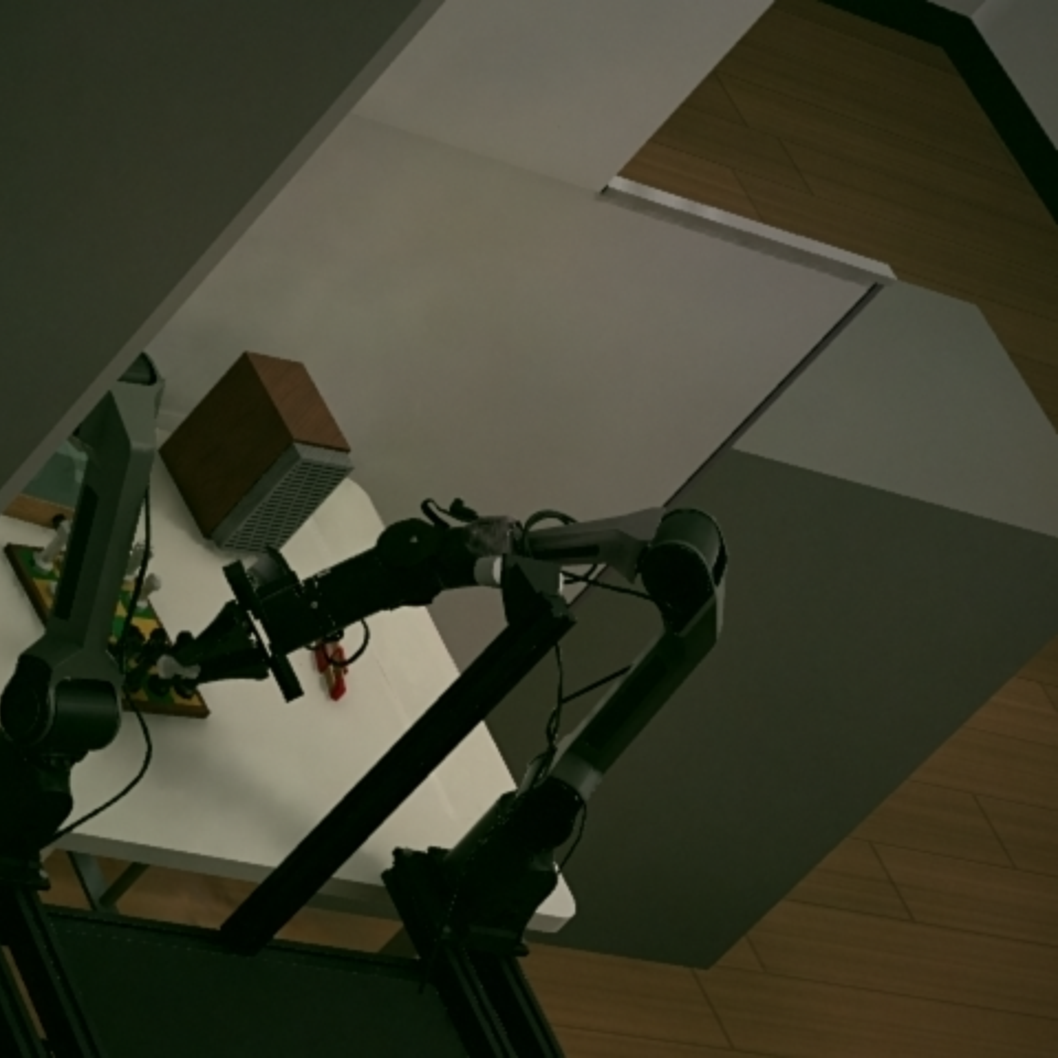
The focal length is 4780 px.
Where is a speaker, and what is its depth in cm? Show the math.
Location: (203, 452)
Endpoints: (172, 480), (317, 389)
Size in pixels = sqrt((317 - 172)^2 + (480 - 389)^2) = 171 px
Actual size: about 17.4 cm
Distance = focal length * actual size / size in pixels = 4780 * 17.4 / 171 = 486.4 cm
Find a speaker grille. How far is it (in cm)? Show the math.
Location: (287, 497)
Endpoints: (235, 553), (328, 449)
Size in pixels = sqrt((328 - 235)^2 + (553 - 449)^2) = 140 px
Actual size: about 14.6 cm
Distance = focal length * actual size / size in pixels = 4780 * 14.6 / 140 = 498.5 cm
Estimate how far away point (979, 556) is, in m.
5.880
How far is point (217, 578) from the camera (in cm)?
476.0
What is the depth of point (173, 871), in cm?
576.5
